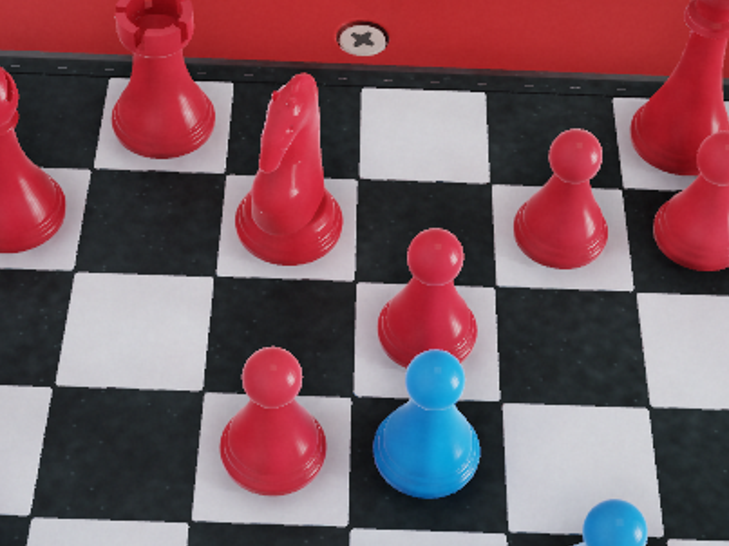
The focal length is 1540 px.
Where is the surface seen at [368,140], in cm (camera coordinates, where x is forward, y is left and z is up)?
(25.7, -0.1, 2.2)

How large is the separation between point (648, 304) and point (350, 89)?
0.214 ft

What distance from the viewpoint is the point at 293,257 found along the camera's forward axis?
23.8 centimetres

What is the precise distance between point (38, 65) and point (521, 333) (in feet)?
0.321

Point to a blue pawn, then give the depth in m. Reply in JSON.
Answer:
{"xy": [427, 447], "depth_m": 0.209}

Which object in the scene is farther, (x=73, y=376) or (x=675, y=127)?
(x=675, y=127)

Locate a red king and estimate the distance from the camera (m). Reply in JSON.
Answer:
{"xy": [661, 143], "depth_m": 0.253}

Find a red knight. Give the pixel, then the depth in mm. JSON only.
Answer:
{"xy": [292, 190], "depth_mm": 230}

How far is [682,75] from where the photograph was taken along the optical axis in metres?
0.246

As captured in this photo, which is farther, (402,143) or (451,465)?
(402,143)

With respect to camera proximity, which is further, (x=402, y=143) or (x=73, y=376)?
(x=402, y=143)

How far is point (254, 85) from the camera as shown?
0.265m

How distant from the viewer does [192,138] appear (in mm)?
252

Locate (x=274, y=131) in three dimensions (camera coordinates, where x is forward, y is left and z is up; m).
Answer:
(0.221, 0.013, 0.020)

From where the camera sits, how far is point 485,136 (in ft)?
0.849

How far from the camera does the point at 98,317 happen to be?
231 mm

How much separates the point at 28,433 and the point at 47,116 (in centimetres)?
6.4

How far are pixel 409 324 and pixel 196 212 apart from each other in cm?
4.4

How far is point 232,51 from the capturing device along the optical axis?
0.281 m

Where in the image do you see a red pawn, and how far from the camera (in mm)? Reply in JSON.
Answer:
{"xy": [254, 456], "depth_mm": 209}

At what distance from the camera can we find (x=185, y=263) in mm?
239
